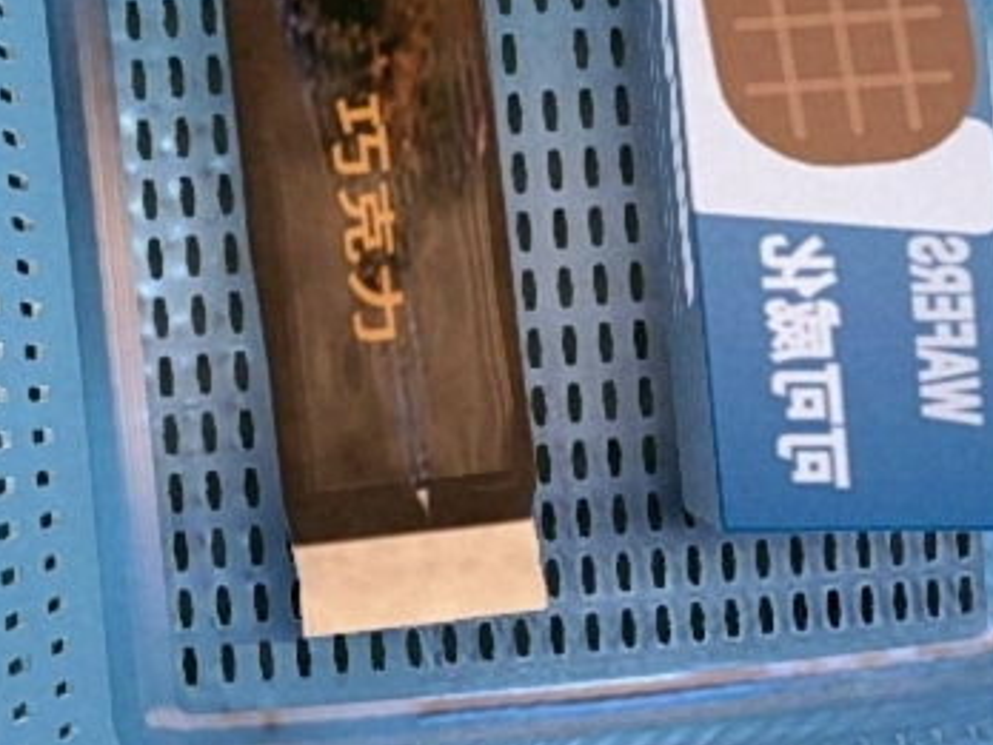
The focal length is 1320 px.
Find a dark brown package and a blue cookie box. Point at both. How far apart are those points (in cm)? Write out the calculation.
Dark brown package: at (378, 166), depth ≈ 23.2 cm
Blue cookie box: at (814, 329), depth ≈ 22.4 cm
Gap across the image ≈ 8.0 cm
Depth gap = 23.2 − 22.4 = 0.8 cm
Total distance = √(gap across the image² + depth gap²) = √(8.0² + 0.8²) = 8.0 cm
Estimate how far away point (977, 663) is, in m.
0.277
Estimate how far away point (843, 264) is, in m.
0.224
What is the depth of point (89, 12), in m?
0.262
